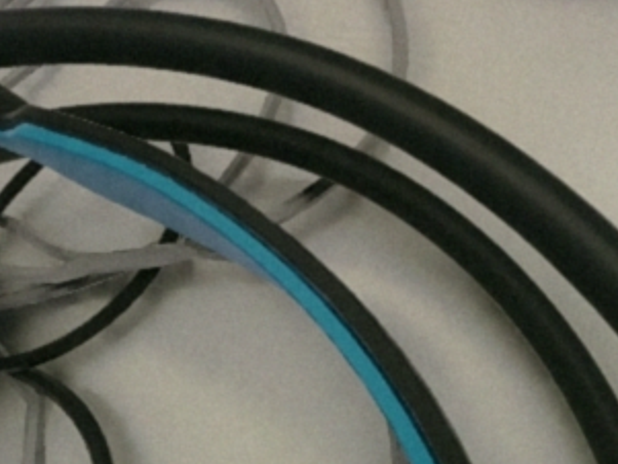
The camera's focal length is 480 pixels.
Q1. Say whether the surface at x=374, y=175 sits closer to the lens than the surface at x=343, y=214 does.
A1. Yes.

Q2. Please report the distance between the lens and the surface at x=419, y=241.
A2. 9.6cm.

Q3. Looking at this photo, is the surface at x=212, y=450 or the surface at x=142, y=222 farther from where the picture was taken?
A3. The surface at x=142, y=222.

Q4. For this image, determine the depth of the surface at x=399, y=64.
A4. 10.6cm.

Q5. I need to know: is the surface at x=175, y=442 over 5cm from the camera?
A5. Yes.

